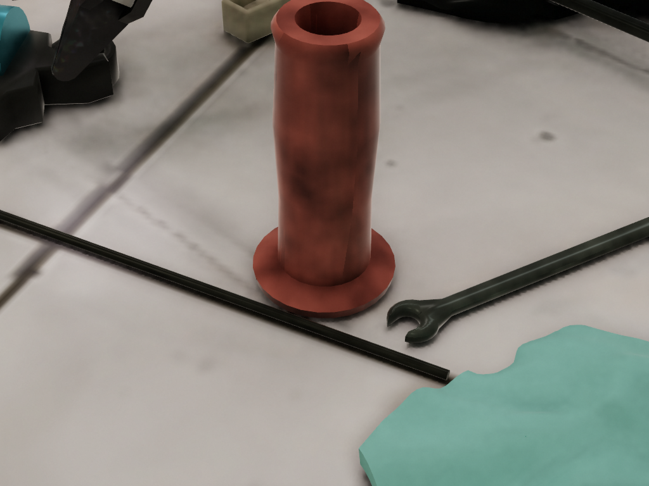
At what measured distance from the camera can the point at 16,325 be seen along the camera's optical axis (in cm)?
29.9

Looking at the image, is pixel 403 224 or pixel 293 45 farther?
pixel 403 224

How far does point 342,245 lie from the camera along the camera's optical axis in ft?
0.965

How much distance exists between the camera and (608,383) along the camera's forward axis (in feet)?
0.874

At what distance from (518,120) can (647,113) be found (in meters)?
0.048

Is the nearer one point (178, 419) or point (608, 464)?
point (608, 464)

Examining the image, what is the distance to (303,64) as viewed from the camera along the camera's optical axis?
255mm

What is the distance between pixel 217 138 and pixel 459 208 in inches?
3.55

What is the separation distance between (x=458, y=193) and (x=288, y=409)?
0.107 m

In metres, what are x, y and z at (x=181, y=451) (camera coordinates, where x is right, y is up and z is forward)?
(-0.037, -0.054, 0.267)

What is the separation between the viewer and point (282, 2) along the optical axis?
1.361ft

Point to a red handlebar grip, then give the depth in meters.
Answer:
(333, 101), 0.260 meters

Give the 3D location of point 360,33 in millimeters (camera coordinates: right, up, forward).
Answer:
(9, 51, 254)

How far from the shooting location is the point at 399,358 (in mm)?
288

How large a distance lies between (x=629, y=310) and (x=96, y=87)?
0.663 feet

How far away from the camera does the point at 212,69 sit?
0.401 m

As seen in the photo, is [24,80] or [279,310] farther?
[24,80]

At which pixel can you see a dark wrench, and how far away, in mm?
(457, 304), 301 mm

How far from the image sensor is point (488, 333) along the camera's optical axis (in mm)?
299

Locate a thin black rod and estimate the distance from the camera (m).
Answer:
[137, 264], 0.315 m
